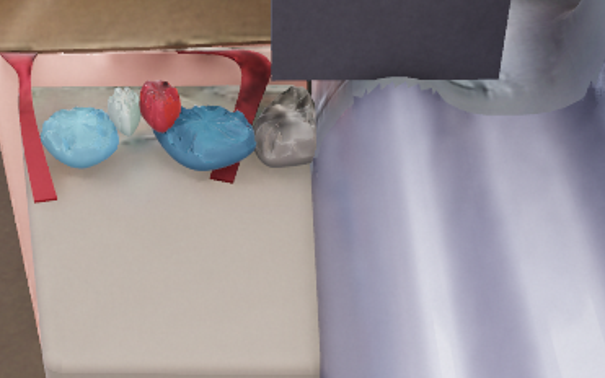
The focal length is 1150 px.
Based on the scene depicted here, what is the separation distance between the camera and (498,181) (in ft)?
2.195

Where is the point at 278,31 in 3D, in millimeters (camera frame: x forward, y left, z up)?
(691, 15, 94)

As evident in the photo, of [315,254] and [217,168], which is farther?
[217,168]

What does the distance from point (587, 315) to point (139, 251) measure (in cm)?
26.0

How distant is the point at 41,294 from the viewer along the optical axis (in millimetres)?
655

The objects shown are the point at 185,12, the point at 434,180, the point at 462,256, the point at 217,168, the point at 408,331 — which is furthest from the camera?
the point at 185,12

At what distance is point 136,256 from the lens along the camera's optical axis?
680mm

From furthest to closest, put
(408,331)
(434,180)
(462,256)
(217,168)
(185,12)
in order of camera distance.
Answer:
(185,12)
(217,168)
(434,180)
(462,256)
(408,331)

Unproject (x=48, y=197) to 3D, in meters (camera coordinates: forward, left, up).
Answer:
(0.717, 0.160, -0.006)

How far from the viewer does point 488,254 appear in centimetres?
61.3

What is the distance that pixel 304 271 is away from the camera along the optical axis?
2.208 ft

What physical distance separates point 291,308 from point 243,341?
36mm

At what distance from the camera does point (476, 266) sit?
1.960ft

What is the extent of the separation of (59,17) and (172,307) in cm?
26.5

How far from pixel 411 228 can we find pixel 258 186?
154 mm

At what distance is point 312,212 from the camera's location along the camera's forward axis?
28.12 inches

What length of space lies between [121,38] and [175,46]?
3.8 cm

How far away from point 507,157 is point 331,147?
0.105m

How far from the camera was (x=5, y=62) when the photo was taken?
2.630 ft

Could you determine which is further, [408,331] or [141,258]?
[141,258]

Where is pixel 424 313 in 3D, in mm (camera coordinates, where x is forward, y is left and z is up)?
(558, -59, -60)

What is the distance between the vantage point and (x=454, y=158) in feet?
2.186

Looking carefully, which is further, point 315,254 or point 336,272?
point 315,254
